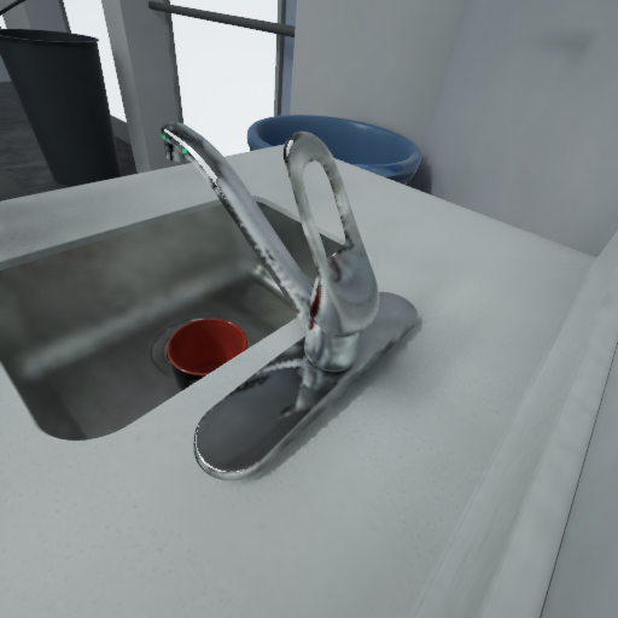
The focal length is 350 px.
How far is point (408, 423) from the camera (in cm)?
27.3
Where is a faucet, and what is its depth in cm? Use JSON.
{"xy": [246, 439], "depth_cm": 23.4}
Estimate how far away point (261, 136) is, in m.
1.12
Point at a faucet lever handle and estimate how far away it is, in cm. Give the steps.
Pixel: (347, 315)
Opposite edges: (316, 136), (349, 336)
Span in the image = sqrt((349 - 316)^2 + (336 - 136)^2) = 203 px
Real span ≈ 12.4 cm
Depth = focal length * real span / span in the image = 350 * 12.4 / 203 = 21.4 cm
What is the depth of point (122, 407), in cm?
42.3
